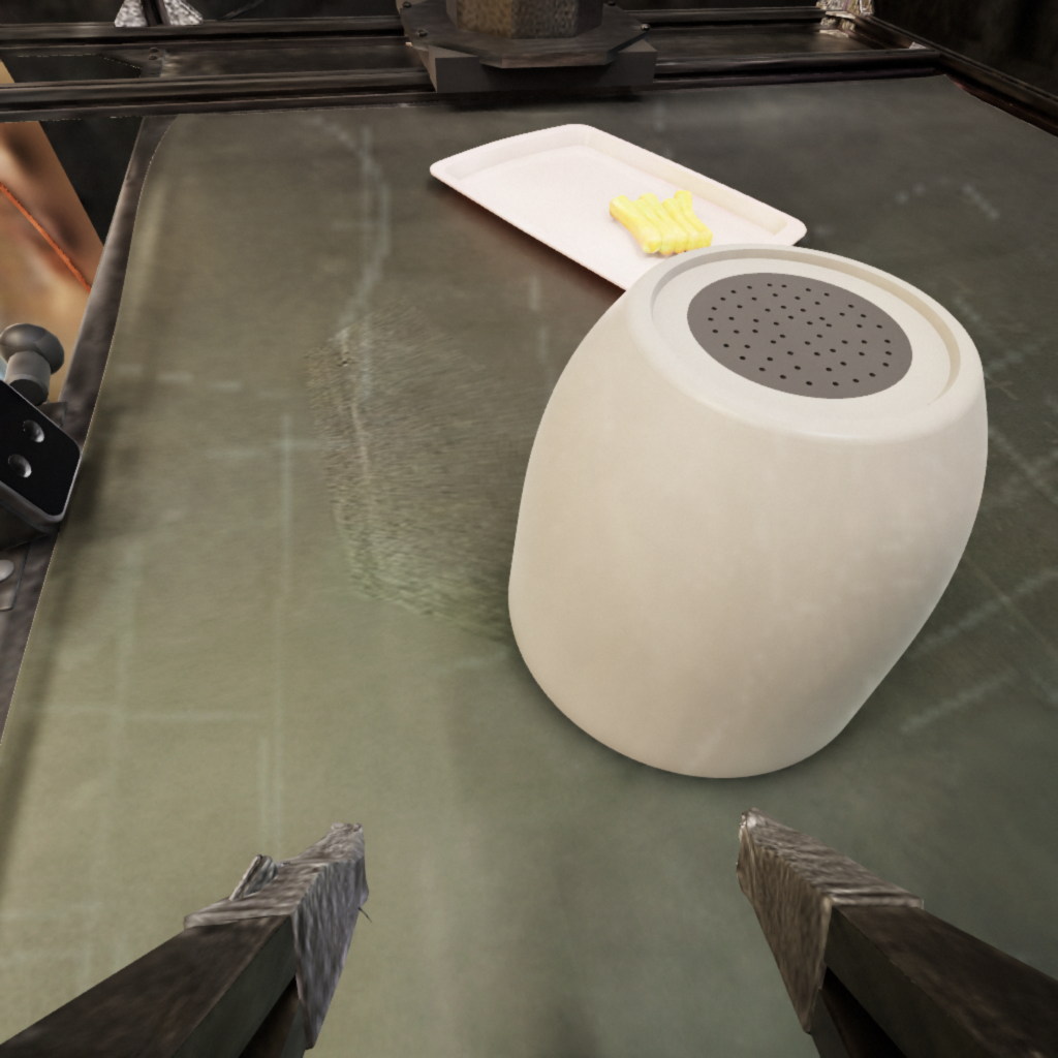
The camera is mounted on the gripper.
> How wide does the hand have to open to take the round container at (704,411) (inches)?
3.9
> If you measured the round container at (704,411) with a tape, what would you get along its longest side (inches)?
5.6
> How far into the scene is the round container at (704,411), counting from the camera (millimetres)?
121
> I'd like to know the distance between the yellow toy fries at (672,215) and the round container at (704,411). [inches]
12.6
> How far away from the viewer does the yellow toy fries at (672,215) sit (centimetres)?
38.6
